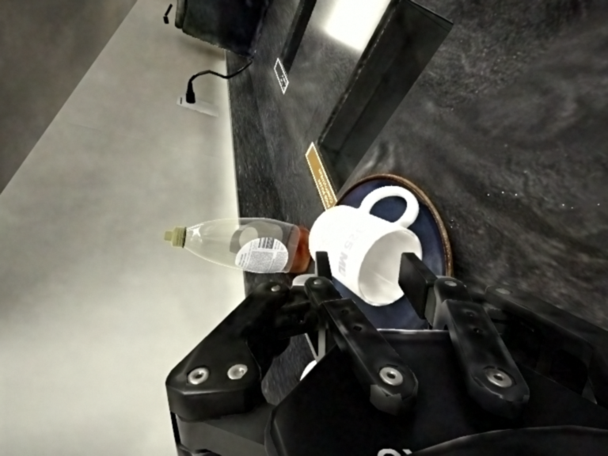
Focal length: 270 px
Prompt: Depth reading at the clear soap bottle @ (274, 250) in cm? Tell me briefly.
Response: About 44.8 cm.

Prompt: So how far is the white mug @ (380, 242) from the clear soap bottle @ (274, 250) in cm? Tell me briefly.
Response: Roughly 18.8 cm in a straight line.

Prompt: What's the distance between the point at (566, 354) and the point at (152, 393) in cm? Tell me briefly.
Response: The distance is about 38.8 cm.

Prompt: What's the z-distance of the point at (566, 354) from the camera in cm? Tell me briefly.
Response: 9.4 cm.

